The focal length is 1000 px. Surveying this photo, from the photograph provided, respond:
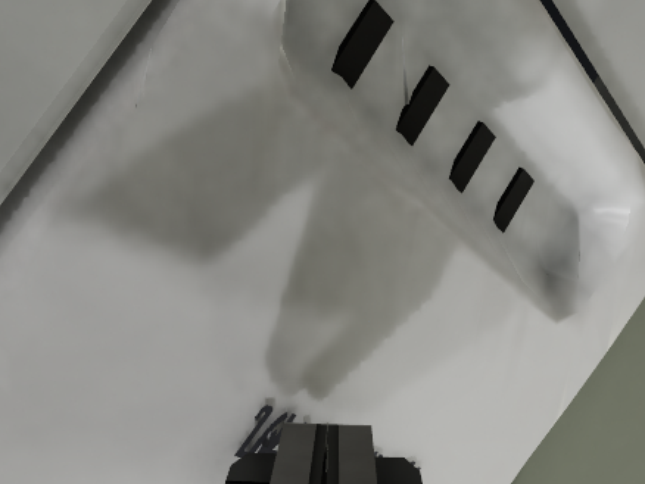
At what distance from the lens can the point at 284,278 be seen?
0.14 meters

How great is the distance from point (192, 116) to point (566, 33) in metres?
0.17

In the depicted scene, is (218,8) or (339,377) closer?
(218,8)

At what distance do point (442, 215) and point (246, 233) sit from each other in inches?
1.64

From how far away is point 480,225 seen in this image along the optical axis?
0.18 metres

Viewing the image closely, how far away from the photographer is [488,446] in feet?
0.70

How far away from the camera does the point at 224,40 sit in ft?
0.38

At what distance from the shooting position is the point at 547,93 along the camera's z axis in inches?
6.78

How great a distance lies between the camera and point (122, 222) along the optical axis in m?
0.12

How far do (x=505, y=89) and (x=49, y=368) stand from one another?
0.09 metres

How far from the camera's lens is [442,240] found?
166 millimetres

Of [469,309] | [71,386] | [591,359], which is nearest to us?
[71,386]

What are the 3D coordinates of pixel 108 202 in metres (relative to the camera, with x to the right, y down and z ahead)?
(-0.025, -0.005, 0.118)

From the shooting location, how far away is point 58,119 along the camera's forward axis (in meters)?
0.11

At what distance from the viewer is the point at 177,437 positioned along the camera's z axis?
147mm

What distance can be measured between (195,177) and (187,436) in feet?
0.14

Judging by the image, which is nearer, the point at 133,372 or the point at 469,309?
the point at 133,372

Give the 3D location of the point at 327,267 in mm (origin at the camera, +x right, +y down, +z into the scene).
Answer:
(1, 4, 150)

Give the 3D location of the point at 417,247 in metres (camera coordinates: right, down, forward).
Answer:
(0.015, 0.001, 0.162)

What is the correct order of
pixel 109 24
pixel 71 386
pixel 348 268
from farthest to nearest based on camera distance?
1. pixel 348 268
2. pixel 71 386
3. pixel 109 24

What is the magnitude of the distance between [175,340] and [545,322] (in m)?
0.09

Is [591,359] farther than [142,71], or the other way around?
[591,359]
